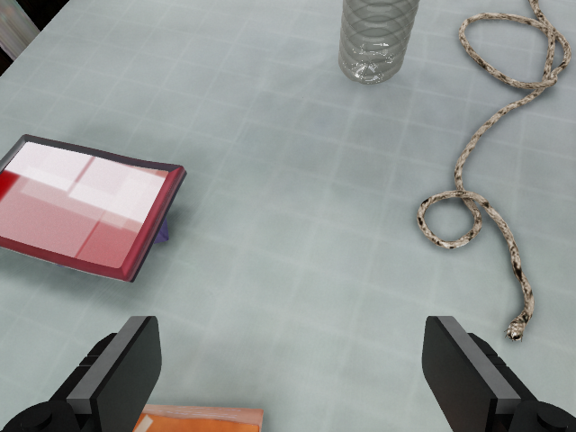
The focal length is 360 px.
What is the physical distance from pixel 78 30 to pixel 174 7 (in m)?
0.11

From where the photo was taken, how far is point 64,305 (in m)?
0.27

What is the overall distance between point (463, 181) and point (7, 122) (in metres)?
0.42

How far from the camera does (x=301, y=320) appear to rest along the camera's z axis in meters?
0.26

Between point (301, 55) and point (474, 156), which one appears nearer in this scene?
point (474, 156)

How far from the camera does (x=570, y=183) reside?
0.942ft

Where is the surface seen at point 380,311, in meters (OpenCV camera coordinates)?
(0.065, 0.067, 0.255)

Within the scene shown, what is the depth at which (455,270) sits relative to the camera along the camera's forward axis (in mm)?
264

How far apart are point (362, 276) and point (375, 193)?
70 mm

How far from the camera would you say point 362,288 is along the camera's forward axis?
0.26 metres

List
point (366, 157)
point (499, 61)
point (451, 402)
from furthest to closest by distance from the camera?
point (499, 61) → point (366, 157) → point (451, 402)

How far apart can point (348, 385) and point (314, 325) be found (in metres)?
0.04

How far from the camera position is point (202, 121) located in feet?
1.11

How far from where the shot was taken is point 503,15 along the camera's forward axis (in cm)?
36.2

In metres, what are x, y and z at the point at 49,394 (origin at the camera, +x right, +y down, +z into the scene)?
(-0.162, 0.121, 0.247)

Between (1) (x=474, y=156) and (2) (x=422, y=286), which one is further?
(1) (x=474, y=156)

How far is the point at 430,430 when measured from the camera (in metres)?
0.22
